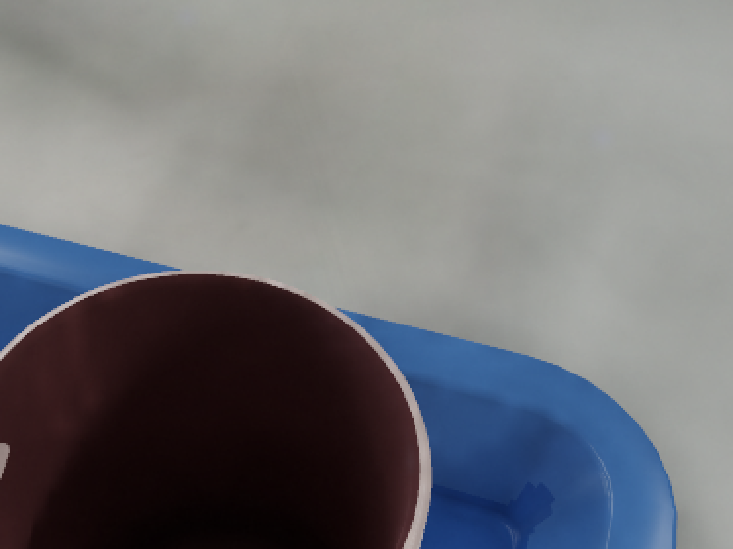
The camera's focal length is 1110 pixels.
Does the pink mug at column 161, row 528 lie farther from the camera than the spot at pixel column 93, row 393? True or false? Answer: true
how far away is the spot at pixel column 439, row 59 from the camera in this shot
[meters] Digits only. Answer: 0.393
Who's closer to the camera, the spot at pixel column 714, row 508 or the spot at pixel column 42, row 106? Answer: spot at pixel column 714, row 508
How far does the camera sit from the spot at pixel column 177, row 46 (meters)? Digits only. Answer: 0.393
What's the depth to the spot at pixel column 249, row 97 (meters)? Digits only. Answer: 0.377
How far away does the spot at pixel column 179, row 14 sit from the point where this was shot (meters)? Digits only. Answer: 0.404
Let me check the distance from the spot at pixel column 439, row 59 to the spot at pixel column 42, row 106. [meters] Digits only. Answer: 0.137
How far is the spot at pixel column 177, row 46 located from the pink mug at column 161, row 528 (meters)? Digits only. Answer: 0.195
